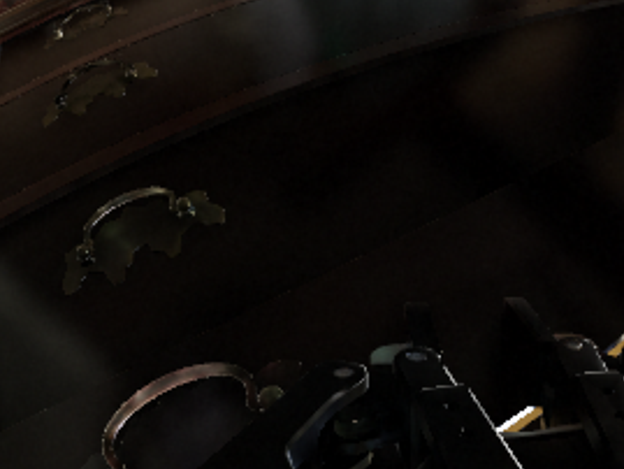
* **depth to point (x=511, y=200):** 0.206 m
* **point (x=205, y=451) range from camera:** 0.152 m
* **camera-to-point (x=504, y=356) distance:** 0.158 m
* **dist the dresser drawer near (x=205, y=49) to point (x=54, y=275):** 0.220 m
* **distant one of point (x=562, y=247), point (x=249, y=49):** Point (x=249, y=49)
* **point (x=249, y=49) ↔ point (x=511, y=200) distance:** 0.253 m
* **sensor-to-dresser drawer near (x=205, y=49) distance:** 0.386 m
* **point (x=205, y=451)–point (x=562, y=247) distance:** 0.156 m
